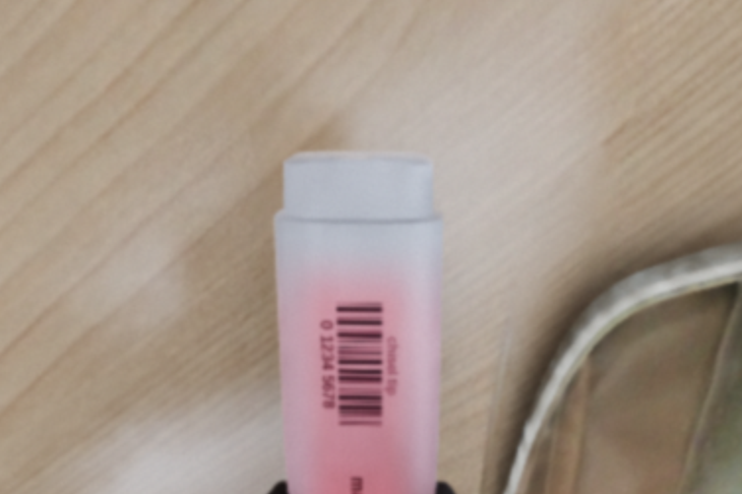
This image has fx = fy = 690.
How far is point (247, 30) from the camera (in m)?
0.153
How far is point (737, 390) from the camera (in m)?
0.194
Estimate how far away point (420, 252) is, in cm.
9.8
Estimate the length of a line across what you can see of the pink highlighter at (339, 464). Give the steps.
Real size ≈ 2.5 cm
Edges: (285, 464), (436, 464)
Apparent size = 436 − 285 = 151 px
